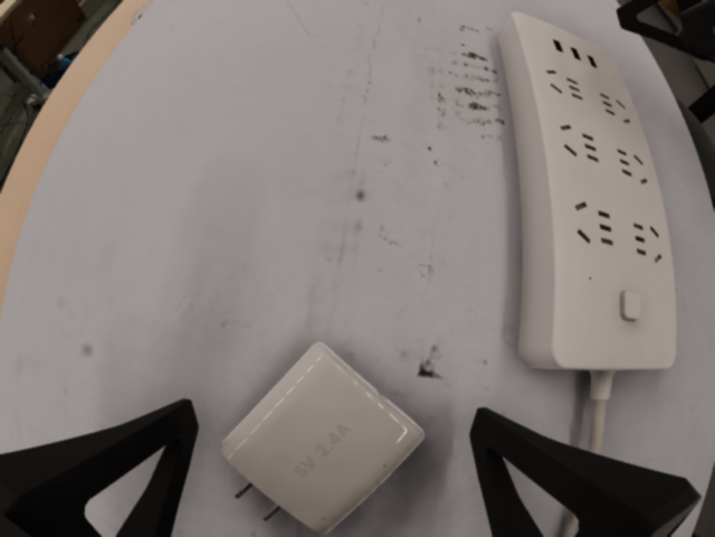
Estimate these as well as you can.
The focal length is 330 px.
(1) Which one is less deep in the scene, the point at (278, 491) or the point at (264, 123)?
Solution: point at (278, 491)
(2) What is the distance between the camera and the white usb wall charger at pixel (299, 450)? Answer in centimeters.
Solution: 8.7
(3) Which is nearest the camera out of the white power strip at pixel (577, 302) and the point at (280, 67)?
Solution: white power strip at pixel (577, 302)
